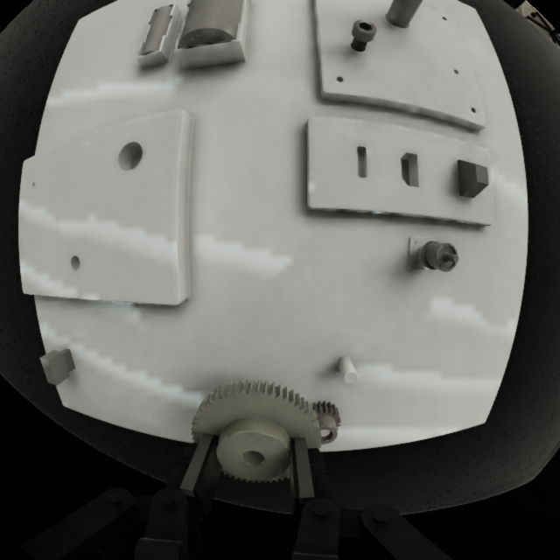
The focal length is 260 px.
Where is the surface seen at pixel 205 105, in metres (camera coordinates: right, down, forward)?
(-0.043, -0.100, 0.119)

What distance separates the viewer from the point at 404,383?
0.467ft

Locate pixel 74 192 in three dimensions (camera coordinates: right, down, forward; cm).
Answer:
(-12.6, -5.3, 11.6)

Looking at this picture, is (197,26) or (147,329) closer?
(197,26)

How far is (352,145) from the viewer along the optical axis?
0.373ft

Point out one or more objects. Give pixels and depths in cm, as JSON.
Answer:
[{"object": "large grey gear", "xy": [248, 418], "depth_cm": 10.1}, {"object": "dark grey angular block", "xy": [478, 179], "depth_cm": 9.7}, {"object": "small grey screw", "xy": [367, 31], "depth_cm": 8.4}, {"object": "small grey rectangular block", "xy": [59, 361], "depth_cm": 13.2}, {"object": "slim grey cylinder", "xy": [152, 41], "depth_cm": 9.7}, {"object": "dark grey flanged cylinder", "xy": [435, 250], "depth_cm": 10.4}]

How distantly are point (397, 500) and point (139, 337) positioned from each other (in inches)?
10.96

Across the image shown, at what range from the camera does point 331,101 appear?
117 mm

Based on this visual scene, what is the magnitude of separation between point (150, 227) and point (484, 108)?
0.750 ft

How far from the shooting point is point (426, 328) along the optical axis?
13.6 centimetres

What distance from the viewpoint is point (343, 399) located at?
0.145 meters

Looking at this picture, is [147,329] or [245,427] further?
[147,329]

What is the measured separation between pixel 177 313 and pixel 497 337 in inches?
8.56

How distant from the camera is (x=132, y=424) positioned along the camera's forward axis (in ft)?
0.514

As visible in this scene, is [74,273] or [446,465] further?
[446,465]

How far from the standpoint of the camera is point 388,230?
128 millimetres

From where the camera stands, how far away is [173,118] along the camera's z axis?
0.356ft

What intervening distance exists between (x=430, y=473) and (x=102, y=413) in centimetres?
29.8
